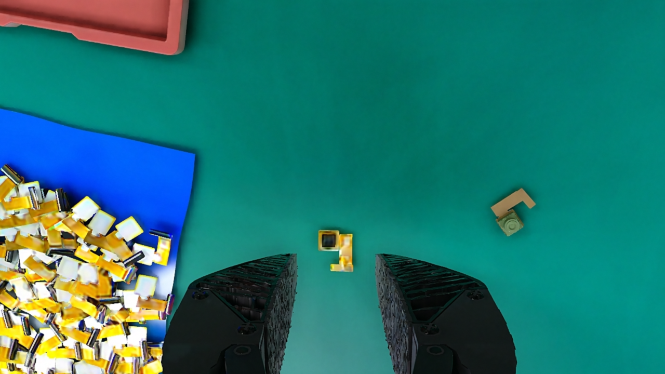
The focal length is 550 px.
depth of the surface at (149, 307)
Answer:
about 23.2 centimetres
camera to the small component located at (514, 223) distance pls
Answer:
about 22.1 centimetres
Range to the surface at (43, 283)?
Answer:
about 22.9 centimetres
how far away is the surface at (601, 302) from the camera in this shot
Answer:
about 23.7 centimetres
Does the gap between the lens and the surface at (558, 199) exceed 10 centimetres?
Answer:
yes
For this image, determine the depth of the surface at (639, 364).
Answer:
about 24.5 centimetres
depth of the surface at (475, 239)
Answer:
about 23.0 centimetres
Depth to the surface at (552, 188), please.
Answer:
about 22.4 centimetres
